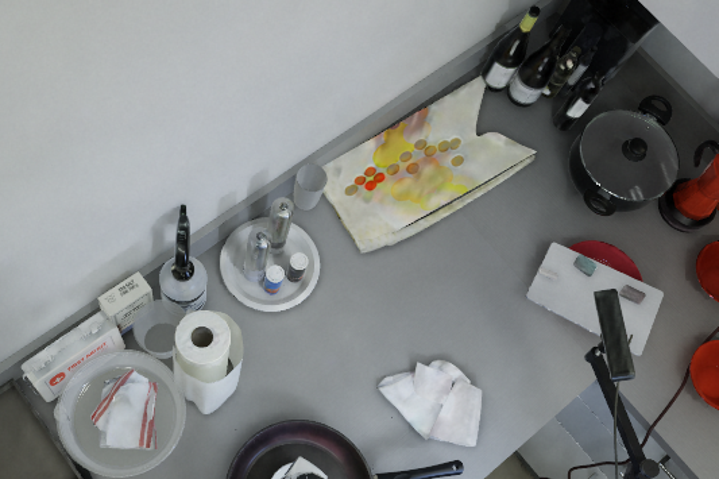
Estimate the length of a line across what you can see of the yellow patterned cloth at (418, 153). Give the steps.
Real span ≈ 26.0 cm
Edges: (400, 121), (452, 211)
Span in the image = sqrt((452 - 400)^2 + (211 - 121)^2) = 104 px
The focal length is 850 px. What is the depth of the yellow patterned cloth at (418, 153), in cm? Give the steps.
Distance = focal length * real span / span in the image = 850 * 26.0 / 104 = 212.5 cm
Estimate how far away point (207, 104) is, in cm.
140.0
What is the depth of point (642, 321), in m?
1.960
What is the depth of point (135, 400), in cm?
176.2
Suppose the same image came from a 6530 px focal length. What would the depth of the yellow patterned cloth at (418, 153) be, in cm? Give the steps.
Distance = focal length * real span / span in the image = 6530 * 26.0 / 104 = 1632.5 cm
